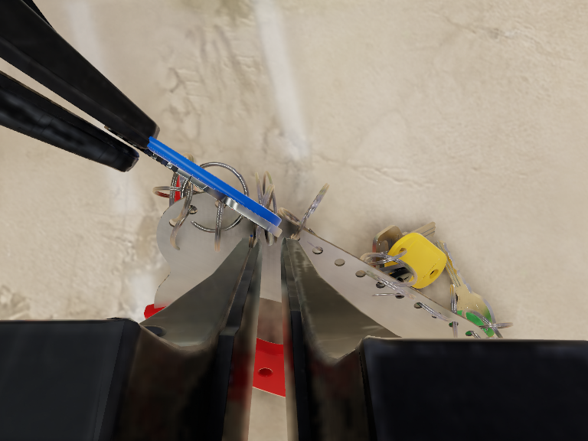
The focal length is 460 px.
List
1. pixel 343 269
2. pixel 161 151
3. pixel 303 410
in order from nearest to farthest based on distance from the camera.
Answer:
pixel 303 410 → pixel 161 151 → pixel 343 269

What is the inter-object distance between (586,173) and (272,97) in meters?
0.167

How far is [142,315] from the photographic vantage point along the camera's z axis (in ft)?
0.757

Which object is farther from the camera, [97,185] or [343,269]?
[97,185]

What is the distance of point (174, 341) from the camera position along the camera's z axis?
0.215ft

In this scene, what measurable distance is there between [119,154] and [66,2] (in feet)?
0.639

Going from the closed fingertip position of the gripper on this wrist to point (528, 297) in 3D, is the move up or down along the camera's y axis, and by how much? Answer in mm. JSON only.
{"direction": "down", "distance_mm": 35}

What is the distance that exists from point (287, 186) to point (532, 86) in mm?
139

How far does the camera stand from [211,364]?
0.230ft

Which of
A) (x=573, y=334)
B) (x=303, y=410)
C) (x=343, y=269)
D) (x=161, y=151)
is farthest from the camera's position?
(x=573, y=334)

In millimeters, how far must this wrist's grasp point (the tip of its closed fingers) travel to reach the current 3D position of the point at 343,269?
37

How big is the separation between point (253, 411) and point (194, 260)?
105mm

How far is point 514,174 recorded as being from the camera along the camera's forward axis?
0.774ft

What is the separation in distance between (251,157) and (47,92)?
0.113 meters

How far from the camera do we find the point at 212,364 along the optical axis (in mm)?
71

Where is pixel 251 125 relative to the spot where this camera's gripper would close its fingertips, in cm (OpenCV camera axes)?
(-1.4, -5.3, 9.5)

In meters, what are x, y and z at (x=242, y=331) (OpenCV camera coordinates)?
(-0.010, 0.022, 0.090)

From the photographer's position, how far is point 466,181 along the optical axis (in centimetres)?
23.6

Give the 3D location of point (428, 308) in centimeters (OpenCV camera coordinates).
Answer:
(5.2, 3.4, 17.5)

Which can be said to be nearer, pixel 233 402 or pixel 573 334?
pixel 233 402

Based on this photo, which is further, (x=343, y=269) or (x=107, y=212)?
(x=107, y=212)

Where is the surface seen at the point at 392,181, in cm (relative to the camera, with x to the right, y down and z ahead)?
(5.1, -2.0, 23.6)

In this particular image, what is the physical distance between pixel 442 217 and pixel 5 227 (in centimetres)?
22.4

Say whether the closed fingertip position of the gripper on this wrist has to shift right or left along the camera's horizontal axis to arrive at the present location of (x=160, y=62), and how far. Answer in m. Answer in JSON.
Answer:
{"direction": "left", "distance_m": 0.063}

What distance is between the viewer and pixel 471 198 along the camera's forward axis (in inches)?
9.25

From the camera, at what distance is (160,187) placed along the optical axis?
0.158 metres

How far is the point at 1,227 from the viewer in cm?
23.4
